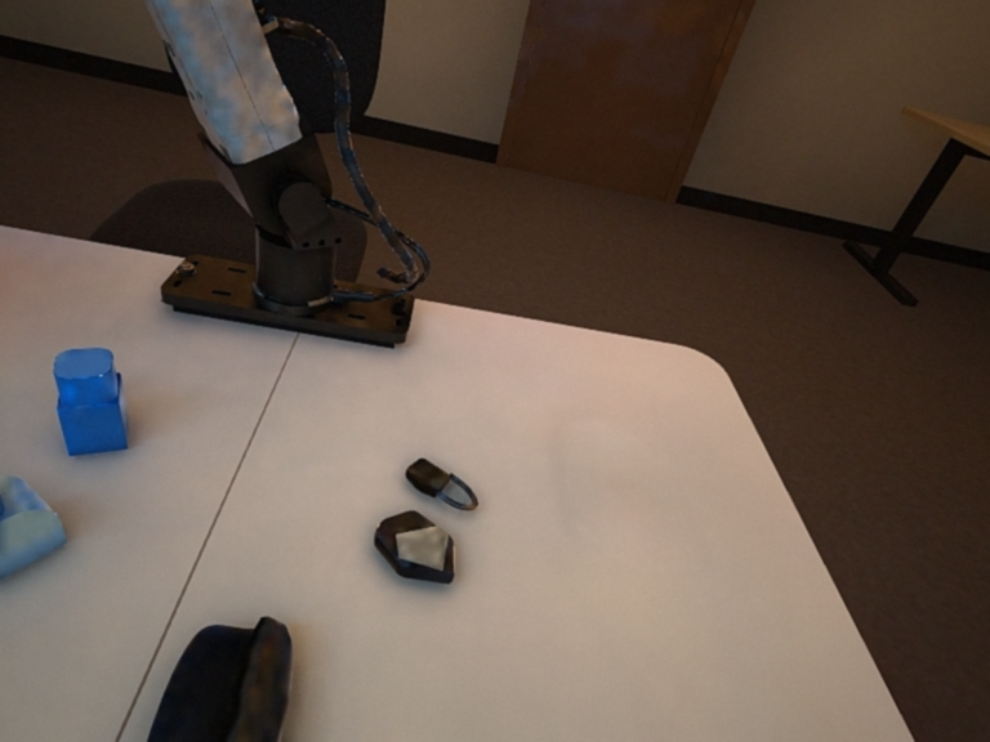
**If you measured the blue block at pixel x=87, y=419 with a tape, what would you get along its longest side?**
I'd say 6.5 cm.

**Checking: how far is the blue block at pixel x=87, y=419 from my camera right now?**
About 36.3 cm from the camera.

